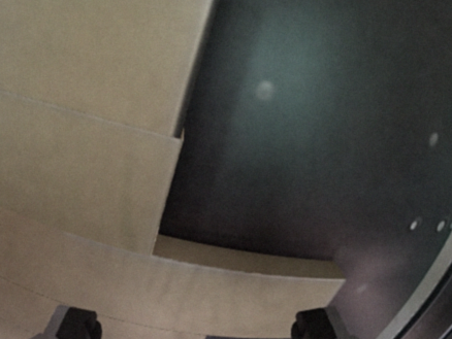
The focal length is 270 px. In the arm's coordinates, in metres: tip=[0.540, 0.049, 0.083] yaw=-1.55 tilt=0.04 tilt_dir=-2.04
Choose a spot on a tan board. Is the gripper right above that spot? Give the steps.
Tan board: pixel (109, 201)
Spot straight below the gripper: (193, 221)
Gap right in the picture: about -0.041 m
Gap up in the picture: about 0.026 m
Picture right, in the arm's axes = (cos(yaw), sin(yaw)) = (cos(-1.55), sin(-1.55)) = (0.021, -1.000)
Picture up, in the arm's axes = (-sin(yaw), cos(yaw)) = (1.000, 0.021)
Move = gap right * picture right + gap up * picture up = -0.041 * (0.021, -1.000) + 0.026 * (1.000, 0.021) = (0.025, 0.042) m
New position = tip + move = (0.540, 0.049) + (0.025, 0.042) = (0.565, 0.091) m
Distance to move = sqrt(0.025^2 + 0.042^2) = 0.049 m
Lined up (within 0.02 m)? 0.049 >= 0.02, so no
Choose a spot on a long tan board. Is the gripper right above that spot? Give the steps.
Long tan board: pixel (104, 272)
Spot straight below the gripper: (193, 221)
Gap right in the picture: about -0.053 m
Gap up in the picture: about -0.025 m
Picture right, in the arm's axes = (cos(yaw), sin(yaw)) = (cos(-1.55), sin(-1.55)) = (0.021, -1.000)
Picture up, in the arm's axes = (-sin(yaw), cos(yaw)) = (1.000, 0.021)
Move = gap right * picture right + gap up * picture up = -0.053 * (0.021, -1.000) + (-0.025) * (1.000, 0.021) = (-0.026, 0.052) m
New position = tip + move = (0.540, 0.049) + (-0.026, 0.052) = (0.514, 0.101) m
Distance to move = sqrt((-0.026)^2 + 0.052^2) = 0.058 m
Lined up (within 0.02 m)? 0.058 >= 0.02, so no
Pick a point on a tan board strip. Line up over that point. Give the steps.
Tan board strip: pixel (131, 19)
Spot straight below the gripper: (193, 221)
Gap right in the picture: about -0.025 m
Gap up in the picture: about 0.111 m
Picture right, in the arm's axes = (cos(yaw), sin(yaw)) = (cos(-1.55), sin(-1.55)) = (0.021, -1.000)
Picture up, in the arm's axes = (-sin(yaw), cos(yaw)) = (1.000, 0.021)
Move = gap right * picture right + gap up * picture up = -0.025 * (0.021, -1.000) + 0.111 * (1.000, 0.021) = (0.110, 0.027) m
New position = tip + move = (0.540, 0.049) + (0.110, 0.027) = (0.650, 0.076) m
Distance to move = sqrt(0.110^2 + 0.027^2) = 0.113 m
Lined up before moving (within 0.02 m)? 0.113 >= 0.02, so no
